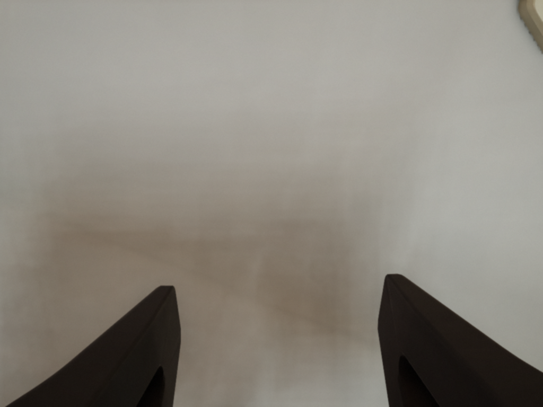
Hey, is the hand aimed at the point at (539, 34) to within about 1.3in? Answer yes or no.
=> no
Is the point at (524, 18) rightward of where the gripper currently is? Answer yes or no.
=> yes
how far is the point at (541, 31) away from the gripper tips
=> 3.7in
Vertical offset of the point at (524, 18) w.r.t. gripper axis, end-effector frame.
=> up: 1.8in
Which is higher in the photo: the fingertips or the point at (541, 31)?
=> the point at (541, 31)
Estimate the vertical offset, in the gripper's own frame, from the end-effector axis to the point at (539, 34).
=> up: 1.6in
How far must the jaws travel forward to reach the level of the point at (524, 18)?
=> 2.1in
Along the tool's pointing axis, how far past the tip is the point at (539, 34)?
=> 2.1in
